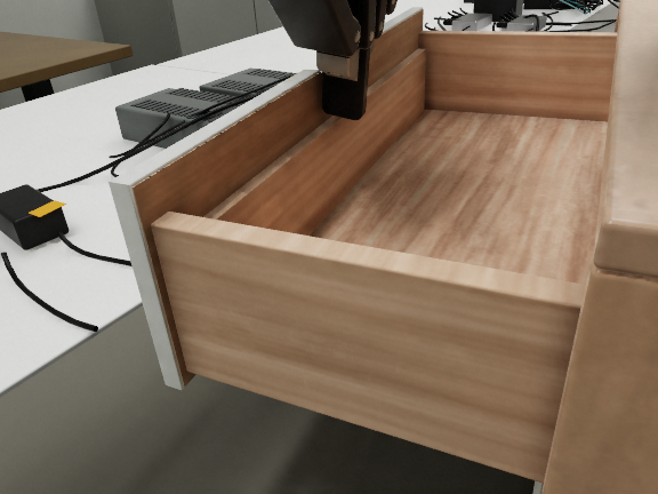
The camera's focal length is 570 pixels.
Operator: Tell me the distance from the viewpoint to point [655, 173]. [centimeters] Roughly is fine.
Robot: Approximately 12 centimetres.
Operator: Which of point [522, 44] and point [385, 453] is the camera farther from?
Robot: Point [522, 44].
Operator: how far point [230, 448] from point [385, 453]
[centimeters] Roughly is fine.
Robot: Approximately 9 centimetres.
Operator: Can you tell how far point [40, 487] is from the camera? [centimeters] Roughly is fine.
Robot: Approximately 31 centimetres.
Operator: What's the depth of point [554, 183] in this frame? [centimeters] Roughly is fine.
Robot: Approximately 32 centimetres.
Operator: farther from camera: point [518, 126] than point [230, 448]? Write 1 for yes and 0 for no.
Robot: 1
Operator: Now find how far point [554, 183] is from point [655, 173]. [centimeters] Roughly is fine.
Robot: Approximately 20 centimetres.
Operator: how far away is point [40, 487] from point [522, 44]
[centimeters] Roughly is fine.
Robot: Approximately 41 centimetres.
